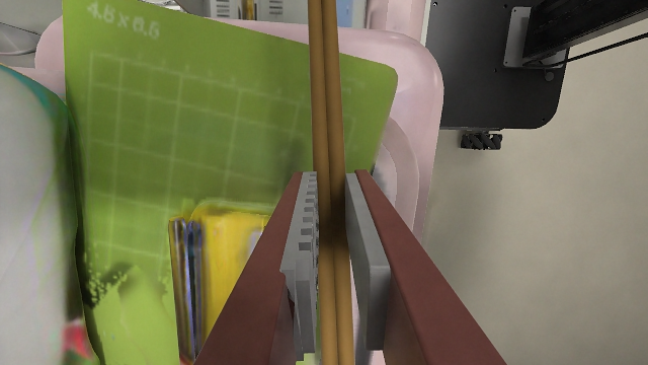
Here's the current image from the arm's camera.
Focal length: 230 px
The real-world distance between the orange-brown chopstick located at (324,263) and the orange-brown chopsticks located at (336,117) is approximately 0.046 m.
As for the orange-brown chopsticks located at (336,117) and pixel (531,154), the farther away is pixel (531,154).
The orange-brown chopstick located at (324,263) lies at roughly 0.075 m from the camera.
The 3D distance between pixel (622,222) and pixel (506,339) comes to 0.837 m.
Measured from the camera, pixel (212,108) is 0.099 m away.
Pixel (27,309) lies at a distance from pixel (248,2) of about 0.436 m.
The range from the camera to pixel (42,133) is 0.089 m.
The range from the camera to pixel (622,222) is 1.164 m.
